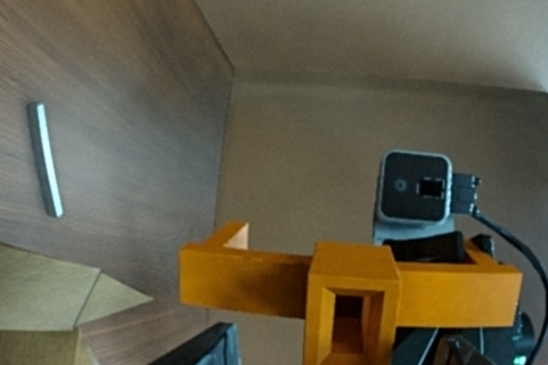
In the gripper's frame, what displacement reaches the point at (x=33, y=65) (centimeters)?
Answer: 28.0 centimeters to the left, 6.2 centimeters up, 22.8 centimeters forward
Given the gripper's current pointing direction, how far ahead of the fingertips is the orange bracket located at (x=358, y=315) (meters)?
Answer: 0.028 meters
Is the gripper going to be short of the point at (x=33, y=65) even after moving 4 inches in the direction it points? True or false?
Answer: true
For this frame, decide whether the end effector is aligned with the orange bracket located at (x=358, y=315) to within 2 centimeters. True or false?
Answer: true
